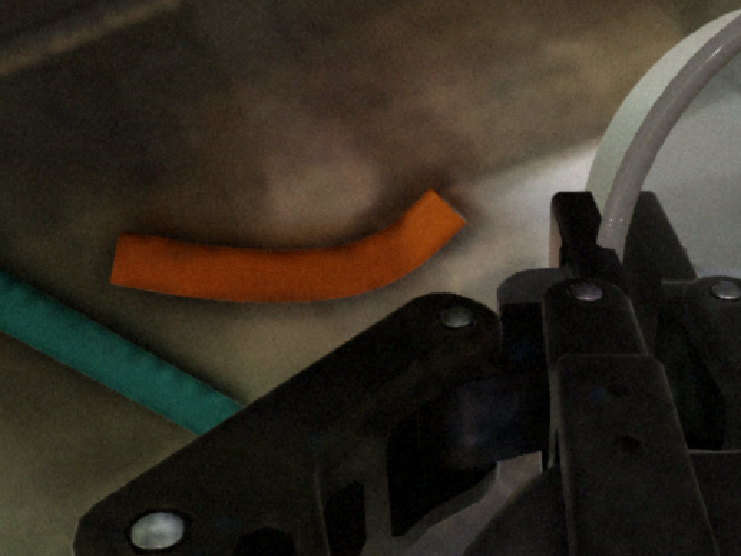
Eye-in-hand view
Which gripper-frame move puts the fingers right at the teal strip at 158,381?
Left 0.119 meters, then down 0.088 meters, then forward 0.087 meters

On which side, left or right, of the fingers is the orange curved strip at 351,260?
Left

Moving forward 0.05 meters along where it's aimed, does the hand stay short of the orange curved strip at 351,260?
Yes

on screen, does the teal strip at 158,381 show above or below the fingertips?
Below

